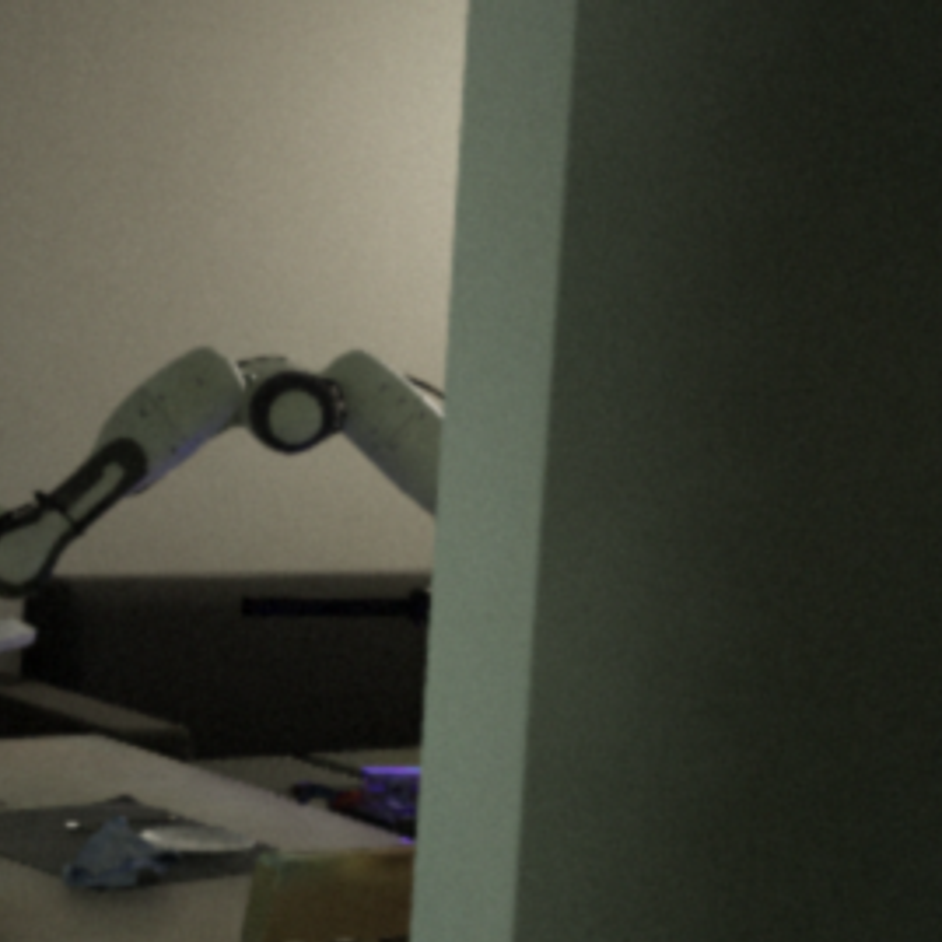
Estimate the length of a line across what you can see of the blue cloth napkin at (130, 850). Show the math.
Real size ≈ 11.6 cm
Edges: (80, 850), (175, 850)
Apparent size = 175 - 80 = 95 px
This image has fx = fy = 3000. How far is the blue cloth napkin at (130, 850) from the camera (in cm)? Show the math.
Distance from the camera = focal length × real size / apparent size = 3000 × 11.6 / 95 = 366.3 cm
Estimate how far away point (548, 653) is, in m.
2.086
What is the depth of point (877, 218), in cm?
219.4
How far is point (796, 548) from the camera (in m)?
2.211
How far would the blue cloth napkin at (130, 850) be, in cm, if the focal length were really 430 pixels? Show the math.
Distance from the camera = focal length × real size / apparent size = 430 × 11.6 / 95 = 52.5 cm
